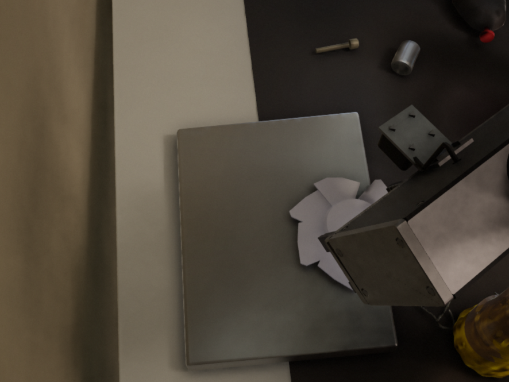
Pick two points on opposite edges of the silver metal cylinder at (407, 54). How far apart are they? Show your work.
True span ≈ 3.2 cm
Edge pixels: (398, 73), (414, 41)
Span in pixels = √((414 - 398)² + (73 - 41)²) = 36 px
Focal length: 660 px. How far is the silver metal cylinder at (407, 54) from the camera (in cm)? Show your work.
Distance from the camera = focal length · true span / span in pixels = 660 · 3.2 / 36 = 58.7 cm
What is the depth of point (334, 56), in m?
0.61
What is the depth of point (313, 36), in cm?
62.2
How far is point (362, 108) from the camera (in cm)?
58.6
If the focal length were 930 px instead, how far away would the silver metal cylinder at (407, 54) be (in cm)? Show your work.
Distance from the camera = focal length · true span / span in pixels = 930 · 3.2 / 36 = 82.7 cm
